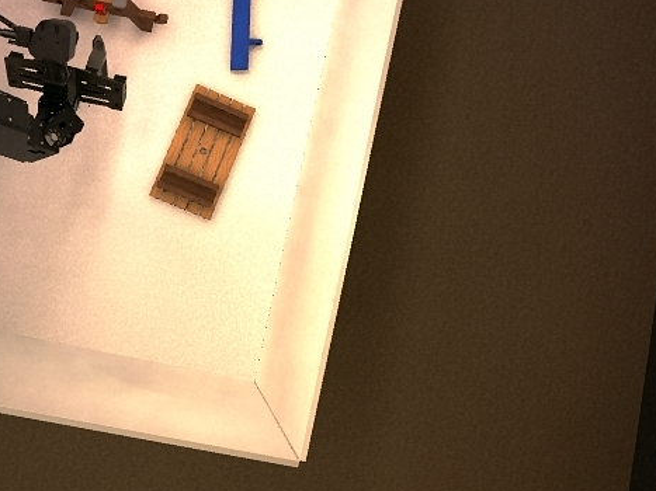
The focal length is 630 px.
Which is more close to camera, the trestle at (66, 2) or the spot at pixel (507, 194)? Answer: trestle at (66, 2)
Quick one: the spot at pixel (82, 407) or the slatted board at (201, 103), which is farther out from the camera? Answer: slatted board at (201, 103)
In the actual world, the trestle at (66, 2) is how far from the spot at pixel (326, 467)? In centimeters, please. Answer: 132.5
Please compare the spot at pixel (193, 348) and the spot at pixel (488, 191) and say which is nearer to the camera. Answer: spot at pixel (193, 348)
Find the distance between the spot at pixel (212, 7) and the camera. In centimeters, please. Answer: 99.2
